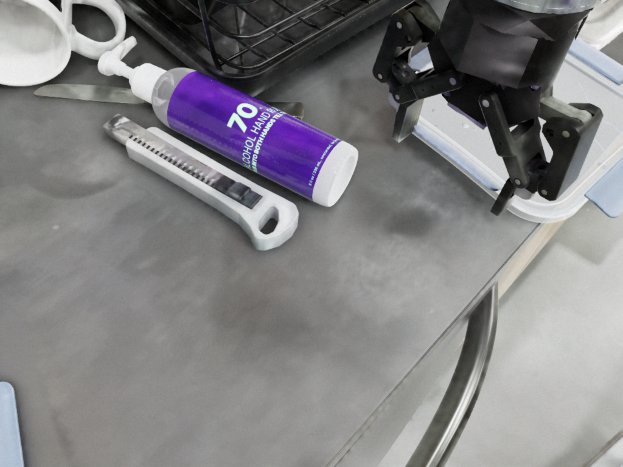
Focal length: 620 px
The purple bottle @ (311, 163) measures 0.047 m across.
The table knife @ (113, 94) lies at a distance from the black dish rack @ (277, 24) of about 0.152 m.
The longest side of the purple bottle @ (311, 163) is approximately 0.156 m.
